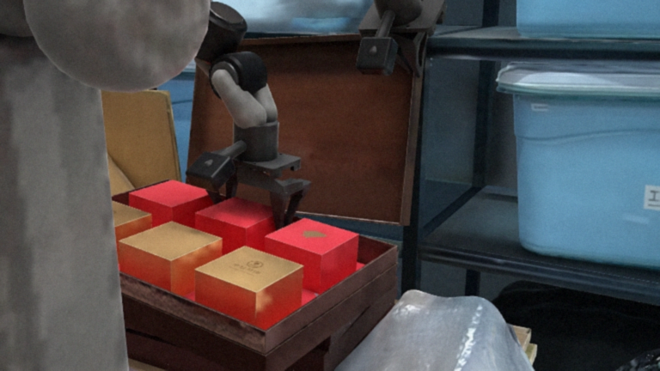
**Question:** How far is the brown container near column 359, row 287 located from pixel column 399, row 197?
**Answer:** approx. 9 inches

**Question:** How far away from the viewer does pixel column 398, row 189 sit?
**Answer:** approx. 37 inches

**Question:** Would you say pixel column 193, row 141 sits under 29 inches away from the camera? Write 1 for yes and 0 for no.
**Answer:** 0

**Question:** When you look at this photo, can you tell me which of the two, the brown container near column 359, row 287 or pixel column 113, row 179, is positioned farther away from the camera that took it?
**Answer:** pixel column 113, row 179

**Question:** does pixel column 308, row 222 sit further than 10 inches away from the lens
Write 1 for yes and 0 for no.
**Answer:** 1

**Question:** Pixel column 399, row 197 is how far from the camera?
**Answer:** approx. 37 inches

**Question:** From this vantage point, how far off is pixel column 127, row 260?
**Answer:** approx. 29 inches

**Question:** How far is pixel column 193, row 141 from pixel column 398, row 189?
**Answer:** approx. 15 inches

